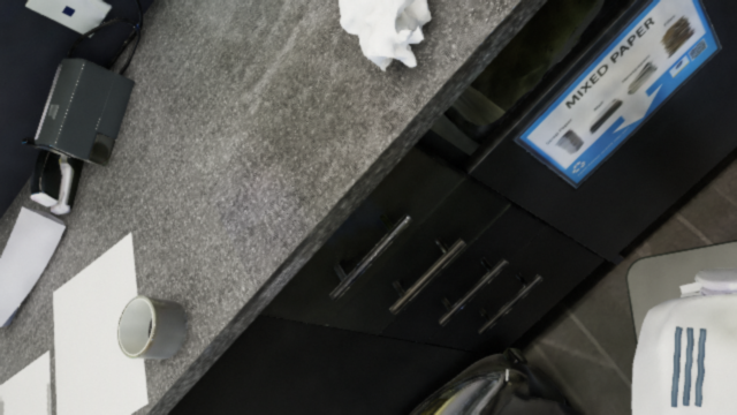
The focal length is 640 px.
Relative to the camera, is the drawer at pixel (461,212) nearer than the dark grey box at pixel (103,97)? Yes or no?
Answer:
yes
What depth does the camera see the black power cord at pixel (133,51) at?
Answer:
~1.132 metres
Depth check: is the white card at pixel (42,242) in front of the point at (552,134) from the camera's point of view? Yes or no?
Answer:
no
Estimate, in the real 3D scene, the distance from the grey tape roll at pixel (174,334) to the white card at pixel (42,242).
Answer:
~0.437 metres
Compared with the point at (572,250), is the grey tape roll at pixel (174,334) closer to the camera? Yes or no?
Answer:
yes
